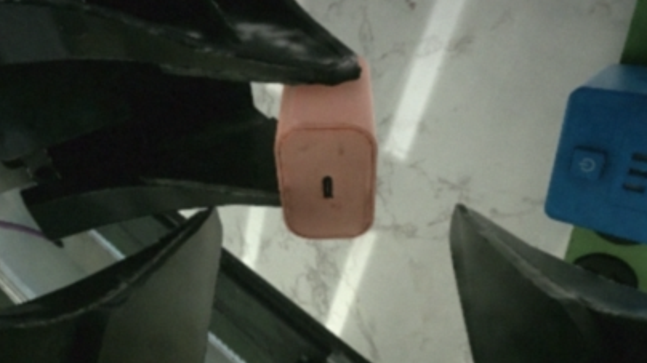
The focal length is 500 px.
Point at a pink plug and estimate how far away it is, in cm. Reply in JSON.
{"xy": [313, 154], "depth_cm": 13.3}
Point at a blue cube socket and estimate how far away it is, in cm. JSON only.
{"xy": [644, 122], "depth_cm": 18.8}
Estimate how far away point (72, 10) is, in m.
0.139
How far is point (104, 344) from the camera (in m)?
0.079
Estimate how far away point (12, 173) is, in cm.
19.7
